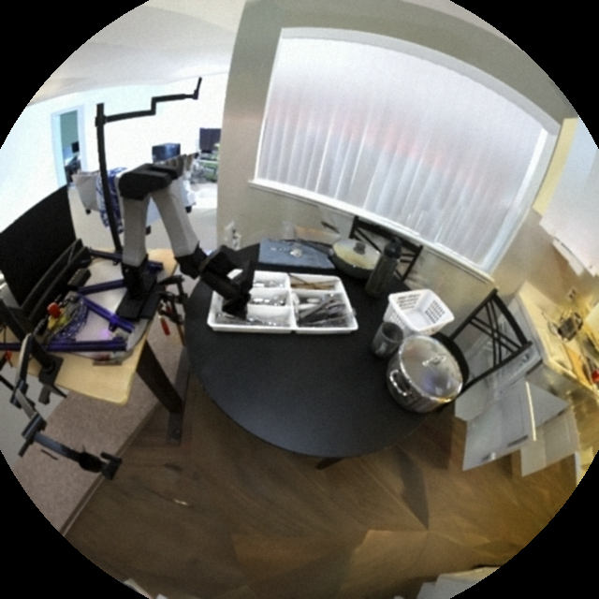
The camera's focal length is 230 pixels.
Which is the closer of the two, the point at <389, 429> or the gray mug at <386, 340>? Answer in a sentence. Comparing the point at <389, 429> with the gray mug at <386, 340>, the nearer to the camera is the point at <389, 429>.
Say the depth of the dark gray water bottle at <381, 277>. Measure in inches. Answer in a sentence. The dark gray water bottle at <381, 277> has a depth from the camera of 35.9 in.
Range to the black screen at <51, 226>? Measure in inches. Answer in a sentence. The distance between the lens and the black screen at <51, 226> is 17.6 in.
From the camera's point of view, which is nearer: the large silver pot at <415, 398> or the black chair at <524, 344>? Answer in a sentence. Between the large silver pot at <415, 398> and the black chair at <524, 344>, the one that comes first in depth is the large silver pot.
Estimate the distance from the camera to the point at <65, 293>. Measure in inches. Answer in a sentence. In this image, the depth of the point at <65, 293> is roughly 21.7 in.
Give me the range from the camera to the point at <300, 408>. Measure in inches. Answer in a sentence. In camera coordinates, the point at <300, 408> has a depth of 22.8 in.
Roughly how far is the gray mug at <386, 340> from the dark gray water bottle at <381, 277> in the actual scene? Measure in inches. Answer in a sentence. The dark gray water bottle at <381, 277> lies at a distance from the gray mug at <386, 340> of about 12.7 in.
I want to know how far the point at <260, 501> is from the camera. Measure in inches. Answer in a sentence. The picture puts the point at <260, 501> at a depth of 33.6 in.
